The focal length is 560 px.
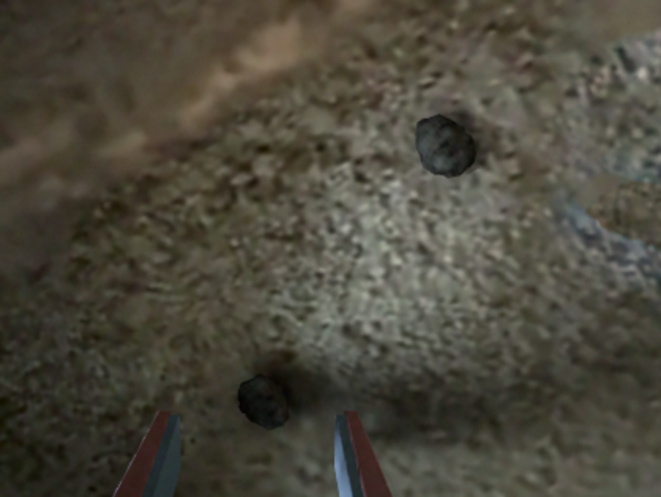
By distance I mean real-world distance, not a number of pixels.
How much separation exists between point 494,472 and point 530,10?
0.532 ft

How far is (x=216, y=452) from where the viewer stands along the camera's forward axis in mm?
217

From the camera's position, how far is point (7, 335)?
20.4 cm

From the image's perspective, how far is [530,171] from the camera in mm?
201

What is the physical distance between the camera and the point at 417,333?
20.2 cm

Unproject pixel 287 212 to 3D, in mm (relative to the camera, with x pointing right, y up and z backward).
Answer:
(-16, 13, -206)

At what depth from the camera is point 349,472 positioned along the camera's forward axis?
160 mm

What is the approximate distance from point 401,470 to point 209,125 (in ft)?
0.47

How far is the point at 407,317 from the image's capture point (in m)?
0.20

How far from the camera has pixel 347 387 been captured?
207 millimetres

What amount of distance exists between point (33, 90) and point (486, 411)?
198mm

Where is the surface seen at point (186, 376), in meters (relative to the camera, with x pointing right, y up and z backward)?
(-0.055, -0.049, -0.211)

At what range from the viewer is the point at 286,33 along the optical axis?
19.9cm

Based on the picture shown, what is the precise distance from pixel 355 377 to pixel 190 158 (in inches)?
3.93

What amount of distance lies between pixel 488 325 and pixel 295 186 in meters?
0.08

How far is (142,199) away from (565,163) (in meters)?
0.15

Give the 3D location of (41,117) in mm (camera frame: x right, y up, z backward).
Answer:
(-106, 48, -195)

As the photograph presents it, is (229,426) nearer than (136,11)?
No

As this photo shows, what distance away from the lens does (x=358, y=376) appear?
20.6 centimetres
